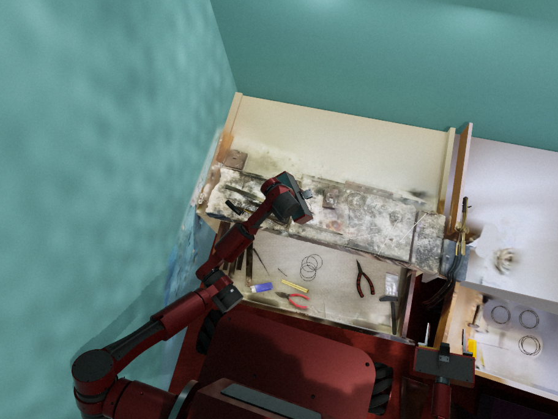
The estimated depth of the point at (229, 388) from the camera is 3.0 ft.
The point at (479, 301) lies at roughly 4.6 ft from the camera.
As far as I can tell, the plastic bag at (390, 290) is 4.9 ft from the camera.
From where the picture was taken, the brick at (355, 187) is about 4.6 ft away.
The distance separating the brick at (355, 187) and the plastic bag at (390, 290) is roughly 1.3 ft.
